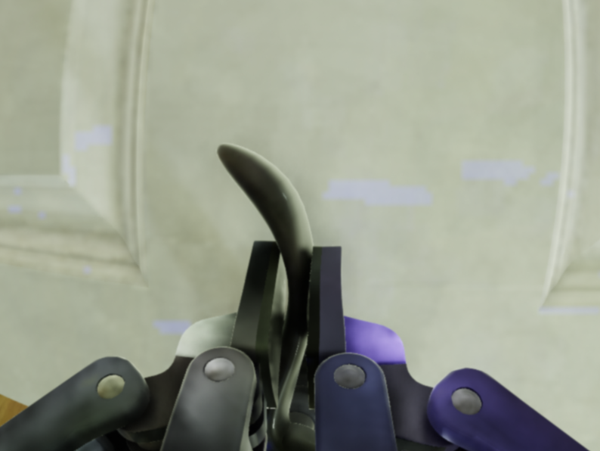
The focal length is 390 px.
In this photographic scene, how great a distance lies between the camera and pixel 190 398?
0.056m

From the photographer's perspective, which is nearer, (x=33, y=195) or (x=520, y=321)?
(x=520, y=321)

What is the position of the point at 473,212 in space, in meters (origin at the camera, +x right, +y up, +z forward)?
(0.067, 0.005, 0.140)

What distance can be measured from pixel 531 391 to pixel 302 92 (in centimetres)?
17.0

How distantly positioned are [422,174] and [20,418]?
0.141 metres

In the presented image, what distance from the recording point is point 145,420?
58 mm

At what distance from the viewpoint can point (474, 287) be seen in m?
0.146

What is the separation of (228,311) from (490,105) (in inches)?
5.28

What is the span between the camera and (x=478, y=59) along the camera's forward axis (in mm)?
128

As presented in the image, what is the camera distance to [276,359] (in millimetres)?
85

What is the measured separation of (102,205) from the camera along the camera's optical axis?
0.548 ft

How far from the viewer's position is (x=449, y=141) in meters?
0.136

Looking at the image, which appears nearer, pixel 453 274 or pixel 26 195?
pixel 453 274

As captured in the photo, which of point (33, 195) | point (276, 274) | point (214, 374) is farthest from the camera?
point (33, 195)

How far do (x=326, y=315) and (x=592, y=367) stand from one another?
6.46 inches

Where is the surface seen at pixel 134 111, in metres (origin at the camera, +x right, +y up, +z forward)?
(-0.072, 0.049, 0.154)

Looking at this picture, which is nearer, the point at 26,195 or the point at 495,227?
the point at 495,227

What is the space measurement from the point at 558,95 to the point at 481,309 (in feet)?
0.309

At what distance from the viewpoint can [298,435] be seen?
110 mm

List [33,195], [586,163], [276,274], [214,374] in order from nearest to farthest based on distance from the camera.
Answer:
[214,374]
[276,274]
[586,163]
[33,195]

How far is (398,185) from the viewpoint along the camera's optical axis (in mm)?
142

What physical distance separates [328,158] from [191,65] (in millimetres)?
66

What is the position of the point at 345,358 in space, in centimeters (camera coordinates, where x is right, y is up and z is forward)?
(0.8, -2.3, 6.4)
